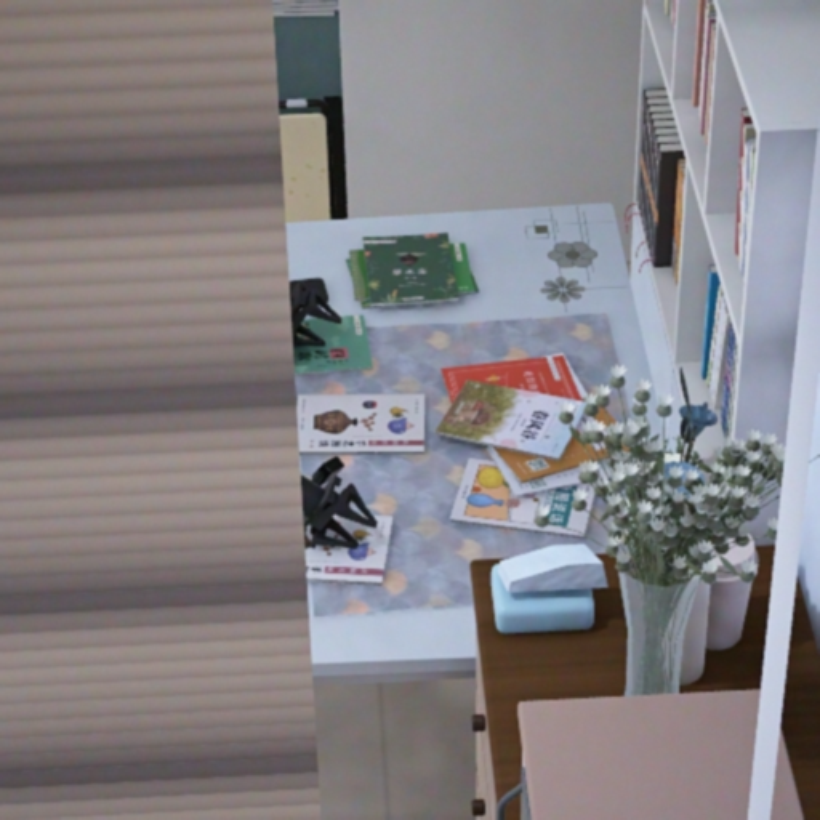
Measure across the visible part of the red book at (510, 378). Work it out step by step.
True size: about 23.4 cm
Endpoints: (443, 380), (573, 378)
Size in pixels = sqrt((573 - 443)^2 + (380 - 378)^2) = 130 px
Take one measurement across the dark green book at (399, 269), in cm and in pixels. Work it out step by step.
True size: about 16.7 cm
Endpoints: (366, 272), (453, 266)
Size in pixels = sqrt((453 - 366)^2 + (272 - 266)^2) = 87 px
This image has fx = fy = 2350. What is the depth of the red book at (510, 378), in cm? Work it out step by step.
Distance = focal length * true size / size in pixels = 2350 * 23.4 / 130 = 423.0 cm
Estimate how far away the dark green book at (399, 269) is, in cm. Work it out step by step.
Distance = focal length * true size / size in pixels = 2350 * 16.7 / 87 = 451.1 cm
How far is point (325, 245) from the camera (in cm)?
465.5
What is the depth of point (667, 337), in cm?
407.6
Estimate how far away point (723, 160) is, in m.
3.55
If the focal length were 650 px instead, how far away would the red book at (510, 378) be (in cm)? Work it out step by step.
Distance = focal length * true size / size in pixels = 650 * 23.4 / 130 = 117.0 cm
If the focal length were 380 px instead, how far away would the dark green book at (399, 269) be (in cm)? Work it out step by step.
Distance = focal length * true size / size in pixels = 380 * 16.7 / 87 = 72.9 cm
